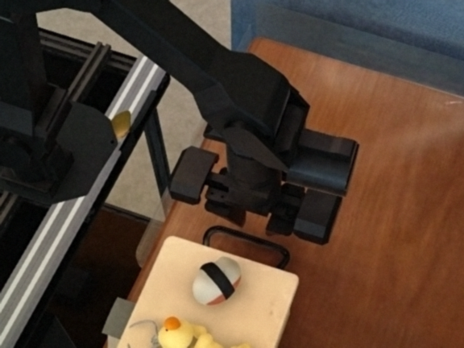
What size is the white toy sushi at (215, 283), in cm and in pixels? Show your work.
Physical size ≈ 5.2 cm
Endpoints: (205, 304), (228, 257)
Size in the image = √((228 - 205)² + (304 - 257)²) = 52 px
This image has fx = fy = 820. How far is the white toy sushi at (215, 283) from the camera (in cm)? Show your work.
Distance = focal length · physical size / size in the image = 820 · 5.2 / 52 = 82.0 cm
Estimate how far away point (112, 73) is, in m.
1.144
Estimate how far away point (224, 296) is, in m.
0.831
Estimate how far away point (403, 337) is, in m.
0.945
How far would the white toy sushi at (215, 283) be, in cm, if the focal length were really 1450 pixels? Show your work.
Distance = focal length · physical size / size in the image = 1450 · 5.2 / 52 = 145.0 cm
